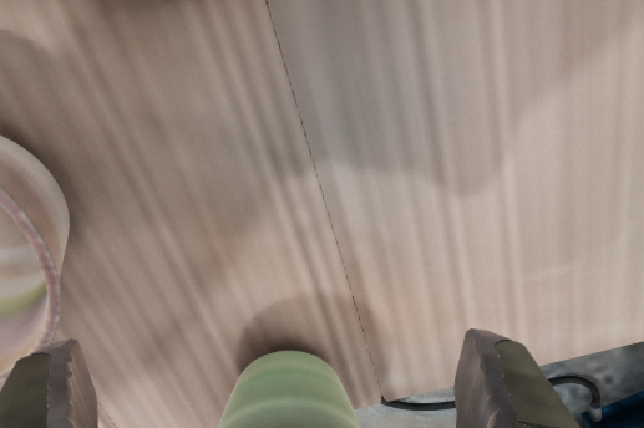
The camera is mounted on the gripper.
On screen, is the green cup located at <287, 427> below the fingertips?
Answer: Yes.
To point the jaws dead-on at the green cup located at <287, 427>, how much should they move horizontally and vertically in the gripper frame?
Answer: Left by 1mm; down by 54mm.
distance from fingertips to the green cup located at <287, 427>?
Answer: Around 58mm.
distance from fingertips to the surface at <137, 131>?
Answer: Around 111mm.
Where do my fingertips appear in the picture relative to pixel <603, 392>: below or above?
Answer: Above.
